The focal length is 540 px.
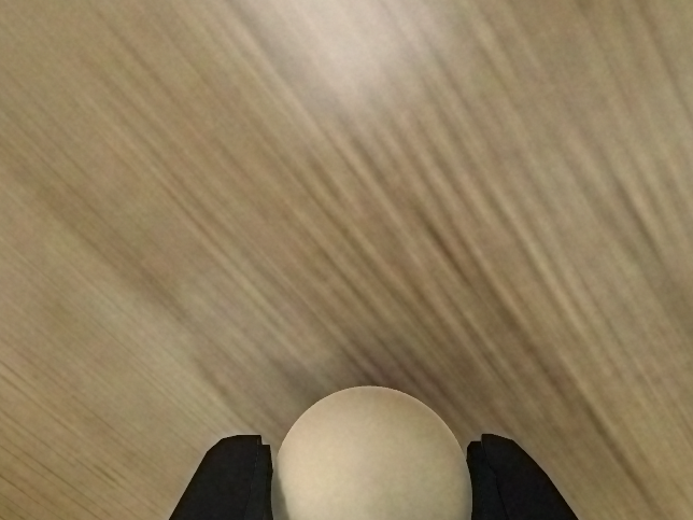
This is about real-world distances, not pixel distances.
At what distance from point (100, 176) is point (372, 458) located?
84 millimetres

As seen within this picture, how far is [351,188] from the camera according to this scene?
121 millimetres

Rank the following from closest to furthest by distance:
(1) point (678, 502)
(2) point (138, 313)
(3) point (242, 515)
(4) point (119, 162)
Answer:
(3) point (242, 515) < (4) point (119, 162) < (2) point (138, 313) < (1) point (678, 502)

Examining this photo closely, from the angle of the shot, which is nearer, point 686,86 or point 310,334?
point 686,86

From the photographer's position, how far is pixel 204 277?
0.133m

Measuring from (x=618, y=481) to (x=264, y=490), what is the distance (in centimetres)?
11.9

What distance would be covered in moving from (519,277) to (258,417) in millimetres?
82

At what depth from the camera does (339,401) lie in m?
0.111

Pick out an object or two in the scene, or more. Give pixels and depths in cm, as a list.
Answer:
- wooden ball (385, 511): 9.5 cm

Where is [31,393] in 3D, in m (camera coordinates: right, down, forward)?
(-0.089, 0.037, 0.152)

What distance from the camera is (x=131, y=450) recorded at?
0.163 meters

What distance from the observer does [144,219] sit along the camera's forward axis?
12.5cm

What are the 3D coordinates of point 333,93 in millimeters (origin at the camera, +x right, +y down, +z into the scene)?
(-3, -34, 110)

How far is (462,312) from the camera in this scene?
0.137 m

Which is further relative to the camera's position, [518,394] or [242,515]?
[518,394]

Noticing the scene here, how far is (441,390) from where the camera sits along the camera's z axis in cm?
15.0

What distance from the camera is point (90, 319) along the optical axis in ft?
0.457

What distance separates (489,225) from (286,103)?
5.3cm
